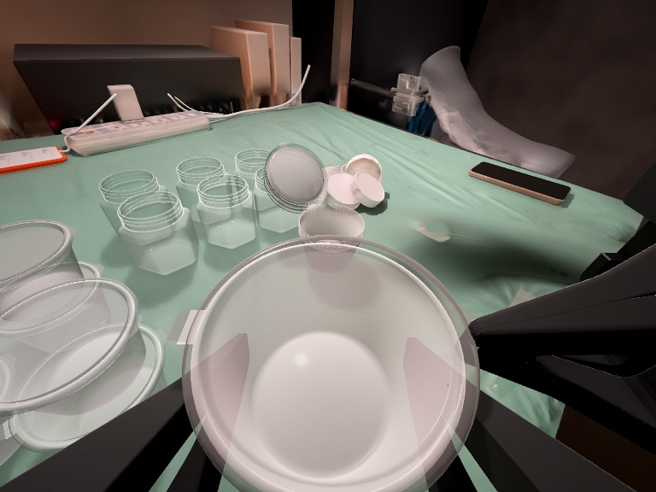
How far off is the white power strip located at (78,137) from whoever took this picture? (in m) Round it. The camera is 0.46 metres from the white power strip located at (78,137).
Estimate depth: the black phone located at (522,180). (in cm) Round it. Looks like 49 centimetres.
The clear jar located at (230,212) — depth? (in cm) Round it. About 29 centimetres from the camera.
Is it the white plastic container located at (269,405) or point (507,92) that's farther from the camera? Point (507,92) is farther.
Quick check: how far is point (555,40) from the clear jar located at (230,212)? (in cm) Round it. Around 175 centimetres, point to point.
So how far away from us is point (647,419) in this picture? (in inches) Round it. Maybe 3 inches.
